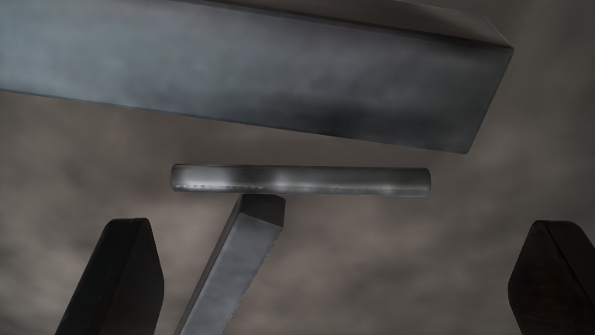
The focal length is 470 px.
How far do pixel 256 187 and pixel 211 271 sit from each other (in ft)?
0.09

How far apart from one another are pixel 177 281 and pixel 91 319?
2.71 inches

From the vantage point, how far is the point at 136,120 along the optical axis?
10.0cm

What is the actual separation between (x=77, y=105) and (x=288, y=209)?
0.05m

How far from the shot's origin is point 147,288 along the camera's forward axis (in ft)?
0.27

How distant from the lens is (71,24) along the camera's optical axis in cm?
6.9

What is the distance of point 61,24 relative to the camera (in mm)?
69

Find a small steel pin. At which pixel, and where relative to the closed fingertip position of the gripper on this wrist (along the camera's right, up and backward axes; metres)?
(219,177), offset (-0.024, 0.010, -0.006)

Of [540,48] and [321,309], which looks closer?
[540,48]

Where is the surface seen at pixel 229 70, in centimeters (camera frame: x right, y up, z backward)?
(-1.1, 1.5, -7.3)

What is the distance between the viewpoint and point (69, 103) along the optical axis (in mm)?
97

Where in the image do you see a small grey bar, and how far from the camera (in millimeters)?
(229, 267), 110 millimeters

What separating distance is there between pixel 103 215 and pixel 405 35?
86 mm

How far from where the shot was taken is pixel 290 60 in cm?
7.2

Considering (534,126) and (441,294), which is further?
(441,294)

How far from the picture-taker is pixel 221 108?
77 millimetres

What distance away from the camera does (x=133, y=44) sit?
0.232 feet

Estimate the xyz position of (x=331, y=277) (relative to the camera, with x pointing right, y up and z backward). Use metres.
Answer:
(0.009, -0.030, -0.129)

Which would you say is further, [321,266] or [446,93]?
[321,266]
